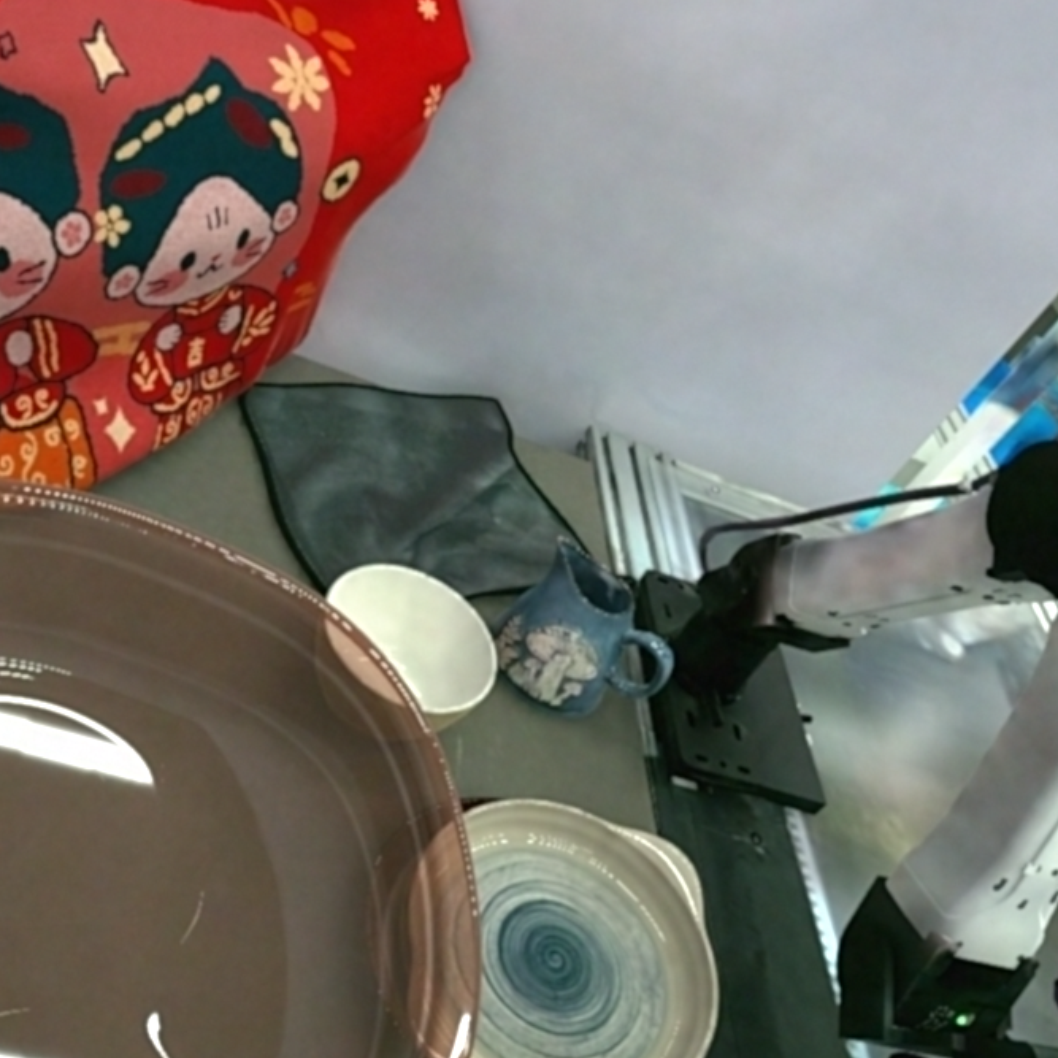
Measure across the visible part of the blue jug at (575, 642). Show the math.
Actual span ≈ 11.3 cm
Edge pixels: (519, 598), (645, 697)
Span in pixels = √((645 - 519)² + (697 - 598)²) = 160 px
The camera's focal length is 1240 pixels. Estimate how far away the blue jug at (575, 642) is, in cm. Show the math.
Distance = focal length · actual span / span in pixels = 1240 · 11.3 / 160 = 87.6 cm
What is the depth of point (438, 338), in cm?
111.5
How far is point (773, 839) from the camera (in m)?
0.880
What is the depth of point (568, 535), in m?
1.038
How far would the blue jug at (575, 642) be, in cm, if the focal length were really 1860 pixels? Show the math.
Distance = focal length · actual span / span in pixels = 1860 · 11.3 / 160 = 131.4 cm
